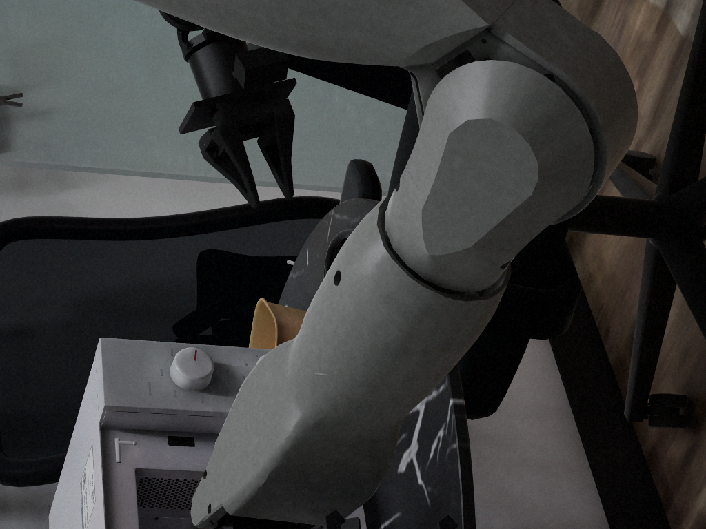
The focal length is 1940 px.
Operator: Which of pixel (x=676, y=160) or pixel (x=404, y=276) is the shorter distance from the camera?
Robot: pixel (x=404, y=276)
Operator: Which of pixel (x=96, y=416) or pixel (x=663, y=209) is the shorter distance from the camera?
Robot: pixel (x=96, y=416)
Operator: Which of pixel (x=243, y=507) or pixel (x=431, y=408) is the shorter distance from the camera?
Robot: pixel (x=243, y=507)
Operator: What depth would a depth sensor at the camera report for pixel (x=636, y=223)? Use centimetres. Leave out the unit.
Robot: 255
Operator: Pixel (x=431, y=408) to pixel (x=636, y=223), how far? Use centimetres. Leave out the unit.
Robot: 97
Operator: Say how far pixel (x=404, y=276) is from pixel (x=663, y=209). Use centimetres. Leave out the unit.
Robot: 142
